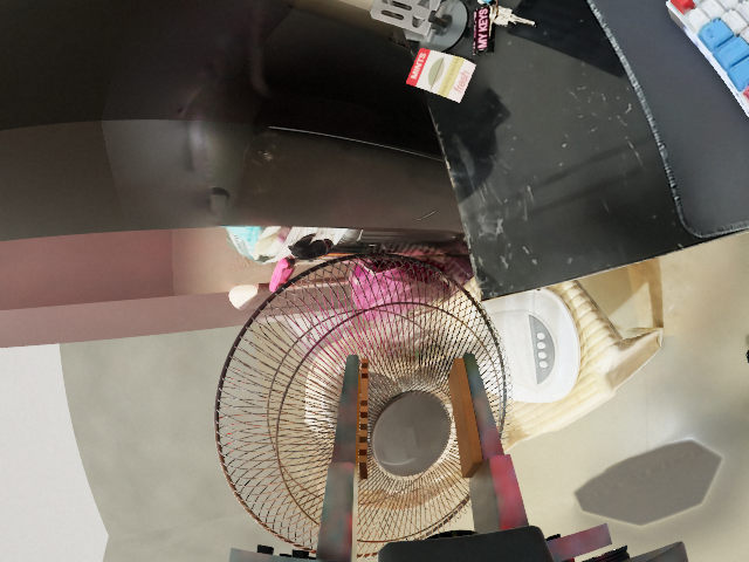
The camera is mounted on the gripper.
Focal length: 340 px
[INFO] remaining stroke from fingertips to pixel (681, 193): 116 millimeters
[INFO] fingertips to pixel (700, 115): 294 millimeters
[INFO] pixel (681, 193) left-right relation to gripper: Right
[INFO] left or right from the fingertips to pixel (609, 21): Right
[INFO] jaw tips to pixel (609, 21) forward along the tool axis: 235 millimeters
